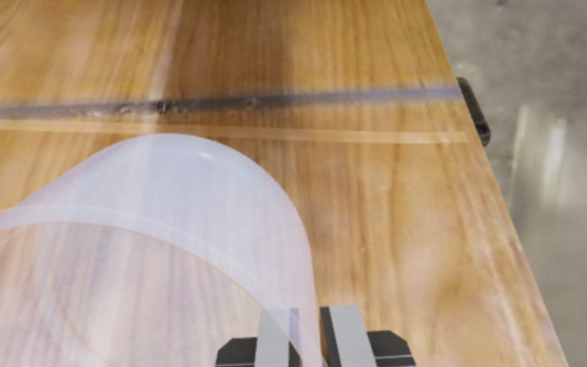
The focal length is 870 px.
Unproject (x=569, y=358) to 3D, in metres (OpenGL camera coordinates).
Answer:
(0.327, -0.206, -1.057)

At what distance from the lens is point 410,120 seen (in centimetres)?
58.5

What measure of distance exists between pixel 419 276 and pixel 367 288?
2.9 centimetres

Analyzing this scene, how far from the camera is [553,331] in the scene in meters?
0.42

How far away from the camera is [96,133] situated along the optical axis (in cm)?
58.2

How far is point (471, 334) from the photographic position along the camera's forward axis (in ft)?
1.39

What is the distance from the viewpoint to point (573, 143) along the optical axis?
89.1 centimetres

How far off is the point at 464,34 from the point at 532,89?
3.70 inches

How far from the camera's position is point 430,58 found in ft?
2.16

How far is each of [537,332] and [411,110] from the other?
214 millimetres

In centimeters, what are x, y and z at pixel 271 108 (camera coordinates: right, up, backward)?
(-1.6, 5.3, -60.4)

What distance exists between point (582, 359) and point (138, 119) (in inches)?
27.24

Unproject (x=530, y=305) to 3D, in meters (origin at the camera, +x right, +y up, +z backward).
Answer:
(0.117, -0.060, -0.438)

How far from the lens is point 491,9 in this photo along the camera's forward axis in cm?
80.7

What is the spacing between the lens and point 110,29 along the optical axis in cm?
72.1

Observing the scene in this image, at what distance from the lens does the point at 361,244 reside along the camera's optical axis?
480 millimetres
